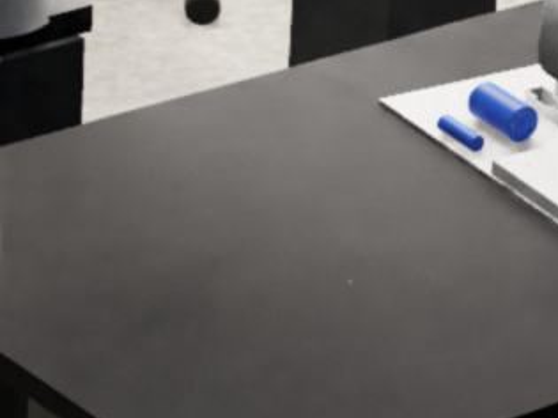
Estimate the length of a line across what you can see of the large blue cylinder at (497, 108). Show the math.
Actual size ≈ 6.5 cm
Opposite edges: (471, 92), (533, 131)
Size in the image = √((533 - 471)² + (131 - 92)²) = 73 px
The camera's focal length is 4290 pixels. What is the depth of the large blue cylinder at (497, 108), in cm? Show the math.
Depth = focal length · actual size / size in the image = 4290 · 6.5 / 73 = 382.0 cm
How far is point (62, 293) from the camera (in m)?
3.353
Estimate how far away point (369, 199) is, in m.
3.553
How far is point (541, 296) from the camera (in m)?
3.420
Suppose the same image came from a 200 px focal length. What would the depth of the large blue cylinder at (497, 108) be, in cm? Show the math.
Depth = focal length · actual size / size in the image = 200 · 6.5 / 73 = 17.8 cm
